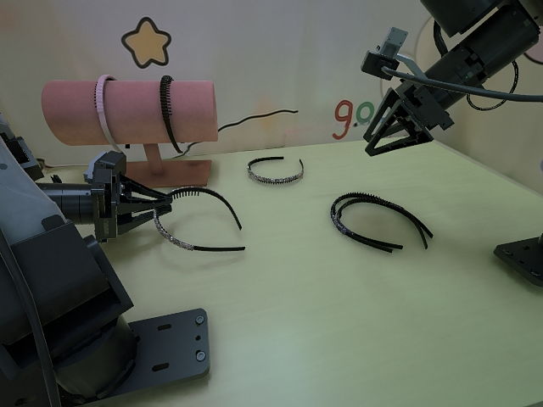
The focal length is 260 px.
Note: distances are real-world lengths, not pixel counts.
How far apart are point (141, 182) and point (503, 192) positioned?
78.2 cm

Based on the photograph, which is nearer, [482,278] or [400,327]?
[400,327]

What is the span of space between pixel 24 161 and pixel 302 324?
0.41m

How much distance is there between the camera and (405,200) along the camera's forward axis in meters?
0.53

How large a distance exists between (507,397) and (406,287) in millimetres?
134

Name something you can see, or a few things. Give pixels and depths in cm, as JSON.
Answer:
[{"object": "black headband", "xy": [165, 105], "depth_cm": 45.8}, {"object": "light pink headband", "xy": [101, 108], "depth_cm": 44.4}, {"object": "pink headband display stand", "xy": [134, 103], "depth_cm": 45.9}, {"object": "beaded headband", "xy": [172, 238], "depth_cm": 35.3}]

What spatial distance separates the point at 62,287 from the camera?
18.3cm

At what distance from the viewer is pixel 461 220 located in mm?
474

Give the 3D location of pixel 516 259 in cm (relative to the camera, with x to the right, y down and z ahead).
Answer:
(34.6, 8.0, 36.3)

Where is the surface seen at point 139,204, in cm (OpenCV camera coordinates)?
(-18.6, 0.2, 36.2)

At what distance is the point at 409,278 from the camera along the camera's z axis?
0.36 metres

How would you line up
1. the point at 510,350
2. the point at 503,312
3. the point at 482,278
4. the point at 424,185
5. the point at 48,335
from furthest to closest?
1. the point at 424,185
2. the point at 482,278
3. the point at 503,312
4. the point at 510,350
5. the point at 48,335

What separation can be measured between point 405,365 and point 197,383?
0.22 m

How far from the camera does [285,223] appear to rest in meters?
0.46

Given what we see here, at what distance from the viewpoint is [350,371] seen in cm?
26.6

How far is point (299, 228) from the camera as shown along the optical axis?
450mm

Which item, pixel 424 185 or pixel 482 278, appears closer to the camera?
pixel 482 278

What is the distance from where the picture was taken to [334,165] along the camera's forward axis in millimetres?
649
